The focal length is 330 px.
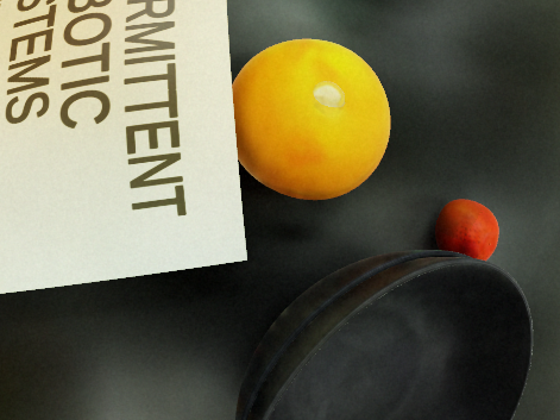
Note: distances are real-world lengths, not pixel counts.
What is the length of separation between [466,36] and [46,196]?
0.30m

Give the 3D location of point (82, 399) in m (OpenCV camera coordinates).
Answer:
(-0.115, 0.107, 0.147)

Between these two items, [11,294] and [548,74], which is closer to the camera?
[11,294]

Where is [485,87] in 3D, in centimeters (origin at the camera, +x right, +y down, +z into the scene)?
(16.5, -10.3, 22.3)

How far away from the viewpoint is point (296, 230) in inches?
7.10

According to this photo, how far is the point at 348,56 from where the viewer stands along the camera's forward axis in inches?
5.09

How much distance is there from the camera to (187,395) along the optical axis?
165 mm

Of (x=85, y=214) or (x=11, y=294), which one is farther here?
(x=11, y=294)

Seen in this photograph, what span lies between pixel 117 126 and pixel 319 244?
0.12 metres

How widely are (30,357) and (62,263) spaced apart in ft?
0.28

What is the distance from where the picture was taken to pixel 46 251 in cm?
10.9

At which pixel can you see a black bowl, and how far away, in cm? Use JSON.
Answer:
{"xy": [383, 378], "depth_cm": 18.1}

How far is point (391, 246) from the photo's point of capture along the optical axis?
0.653 ft

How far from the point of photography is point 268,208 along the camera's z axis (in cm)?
17.5

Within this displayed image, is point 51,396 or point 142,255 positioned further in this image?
point 51,396

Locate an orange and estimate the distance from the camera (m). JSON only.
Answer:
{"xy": [288, 143], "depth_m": 0.127}

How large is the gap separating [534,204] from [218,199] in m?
0.29

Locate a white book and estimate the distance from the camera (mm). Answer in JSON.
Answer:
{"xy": [104, 29], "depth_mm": 112}

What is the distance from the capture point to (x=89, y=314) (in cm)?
14.9

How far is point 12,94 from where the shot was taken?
0.10 metres
